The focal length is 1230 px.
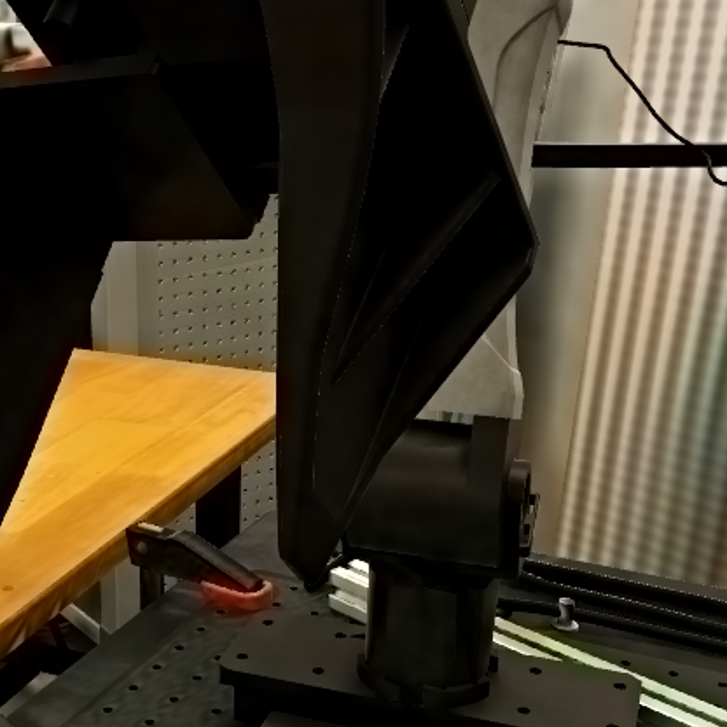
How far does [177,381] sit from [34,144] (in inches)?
39.28

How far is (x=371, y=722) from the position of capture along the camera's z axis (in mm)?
590

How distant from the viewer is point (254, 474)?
1.959 m

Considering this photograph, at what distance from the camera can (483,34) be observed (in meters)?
0.542

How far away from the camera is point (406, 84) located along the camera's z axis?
216 millimetres

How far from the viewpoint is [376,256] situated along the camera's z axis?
0.224m

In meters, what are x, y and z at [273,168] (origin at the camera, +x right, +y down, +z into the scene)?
(-0.020, -0.041, 0.265)

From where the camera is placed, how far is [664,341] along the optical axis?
1847mm

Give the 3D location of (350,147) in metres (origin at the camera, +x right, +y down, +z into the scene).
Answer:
(-0.003, -0.033, 0.195)

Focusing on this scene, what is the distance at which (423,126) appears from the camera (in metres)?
0.224

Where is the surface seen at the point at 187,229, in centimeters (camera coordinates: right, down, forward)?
(-4.0, -3.0, 28.2)

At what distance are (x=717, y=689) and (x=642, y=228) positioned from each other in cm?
125.3

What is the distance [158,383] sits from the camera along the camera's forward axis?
124.7cm

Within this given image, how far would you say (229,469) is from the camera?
1.064 metres
